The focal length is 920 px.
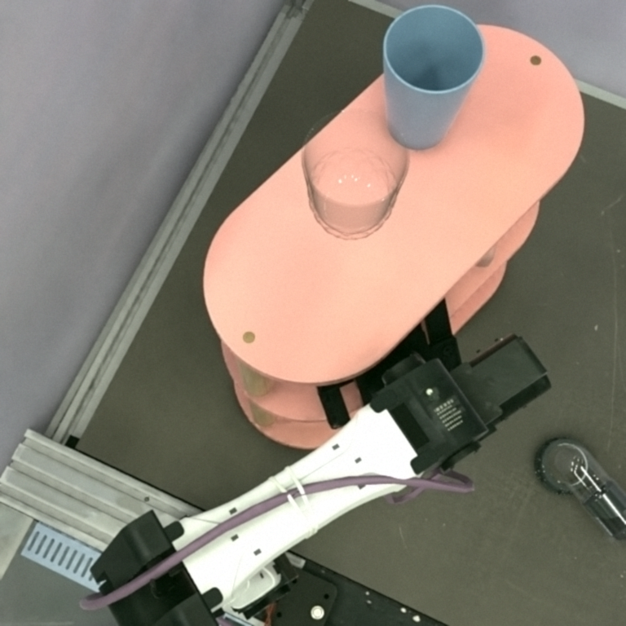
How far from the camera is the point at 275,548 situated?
2.076 feet

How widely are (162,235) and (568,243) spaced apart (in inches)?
20.72

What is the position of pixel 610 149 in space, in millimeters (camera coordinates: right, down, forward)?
(395, -217, 1217)

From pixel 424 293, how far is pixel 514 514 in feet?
1.376

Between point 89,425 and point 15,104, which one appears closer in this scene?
point 15,104

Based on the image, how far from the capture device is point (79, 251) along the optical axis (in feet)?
3.370

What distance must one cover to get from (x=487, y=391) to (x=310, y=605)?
42.9 centimetres

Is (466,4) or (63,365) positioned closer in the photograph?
(63,365)

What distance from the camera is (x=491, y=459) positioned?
1.097m

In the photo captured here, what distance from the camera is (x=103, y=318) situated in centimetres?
119.5

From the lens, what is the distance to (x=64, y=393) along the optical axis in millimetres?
1179

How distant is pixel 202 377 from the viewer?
44.31 inches

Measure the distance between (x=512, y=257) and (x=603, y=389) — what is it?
0.199 m

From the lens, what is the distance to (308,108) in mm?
1235

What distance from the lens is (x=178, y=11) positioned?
100.1 centimetres

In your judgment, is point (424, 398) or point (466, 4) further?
point (466, 4)

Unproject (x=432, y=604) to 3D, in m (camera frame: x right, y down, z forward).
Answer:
(0.136, 0.333, 1.048)
